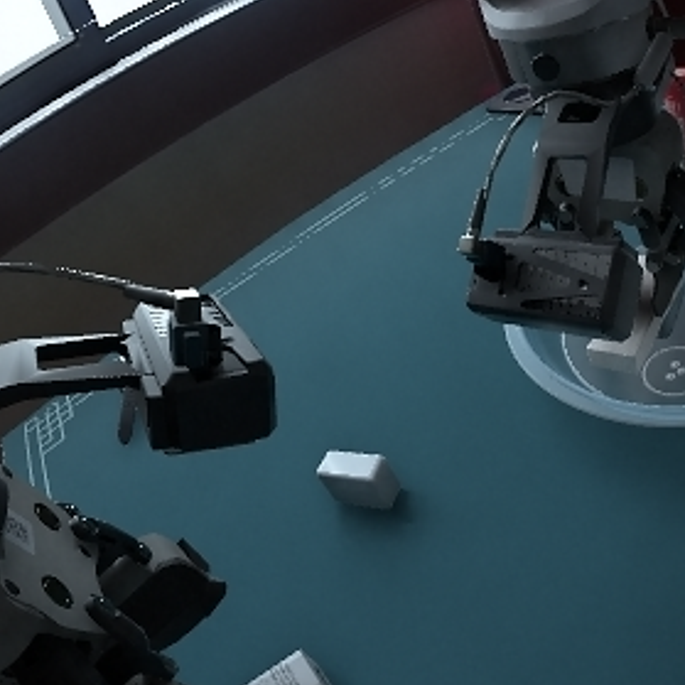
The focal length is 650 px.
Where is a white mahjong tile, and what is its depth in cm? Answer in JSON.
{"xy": [352, 479], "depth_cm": 33.6}
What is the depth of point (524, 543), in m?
0.30
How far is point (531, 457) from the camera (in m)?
0.34
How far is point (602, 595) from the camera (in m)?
0.26
